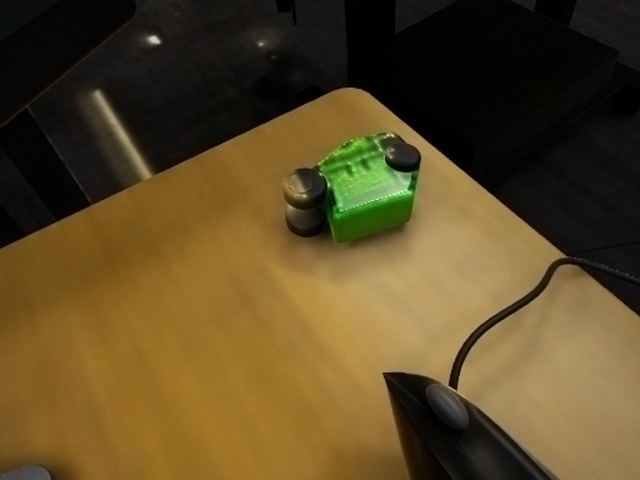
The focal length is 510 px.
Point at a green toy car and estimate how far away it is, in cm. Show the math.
Position in the image: (389, 171)
Edge pixels: (286, 210), (419, 168)
Size in pixels = √((419 − 286)² + (210 − 168)²) = 139 px
Physical size ≈ 7.2 cm
Distance from the camera = focal length × physical size / size in pixels = 510 × 7.2 / 139 = 26.4 cm
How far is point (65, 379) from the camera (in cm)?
23.0
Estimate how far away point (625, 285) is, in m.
1.040
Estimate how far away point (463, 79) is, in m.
1.154
